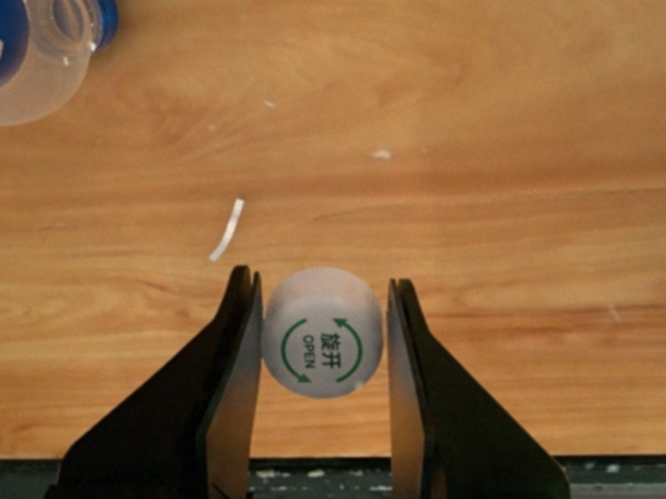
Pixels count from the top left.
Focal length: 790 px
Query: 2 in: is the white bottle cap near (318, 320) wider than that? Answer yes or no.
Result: no
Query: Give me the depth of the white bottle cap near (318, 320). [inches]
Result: 7.3 in
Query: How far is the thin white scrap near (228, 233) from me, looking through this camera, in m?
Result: 0.318 m
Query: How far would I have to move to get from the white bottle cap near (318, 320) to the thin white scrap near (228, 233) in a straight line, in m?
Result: 0.141 m
